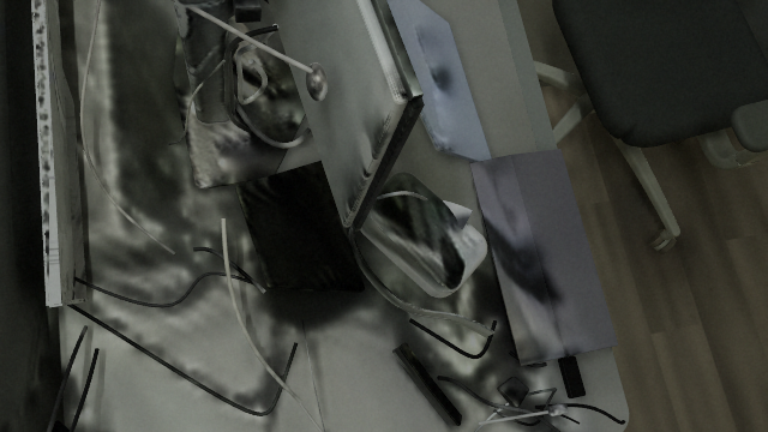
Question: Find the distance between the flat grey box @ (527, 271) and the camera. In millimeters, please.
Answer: 910 millimetres

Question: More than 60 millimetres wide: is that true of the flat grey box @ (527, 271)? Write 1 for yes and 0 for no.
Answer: 1

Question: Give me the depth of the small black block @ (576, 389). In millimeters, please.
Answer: 910 millimetres

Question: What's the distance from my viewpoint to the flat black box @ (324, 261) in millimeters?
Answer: 893 millimetres

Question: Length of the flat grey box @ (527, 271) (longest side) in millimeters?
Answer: 303 millimetres

